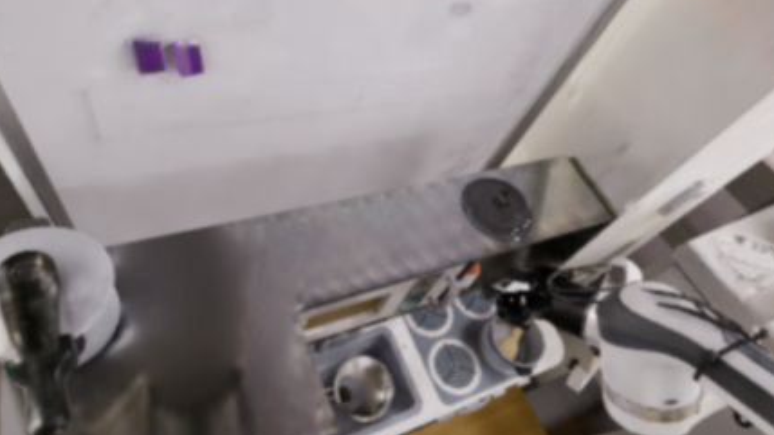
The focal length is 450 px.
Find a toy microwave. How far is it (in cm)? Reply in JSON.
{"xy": [390, 295], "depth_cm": 66.6}
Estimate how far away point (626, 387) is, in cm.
48.8
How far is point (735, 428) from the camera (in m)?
1.042
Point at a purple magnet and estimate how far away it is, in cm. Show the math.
Pixel: (181, 49)
Edge pixels: (184, 39), (191, 75)
Size in the image = √((191 − 184)² + (75 − 39)²) = 37 px
Actual size ≈ 5.0 cm
Distance from the camera = focal length × actual size ÷ size in the image = 450 × 5.0 ÷ 37 = 60.8 cm
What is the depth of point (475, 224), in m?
0.699
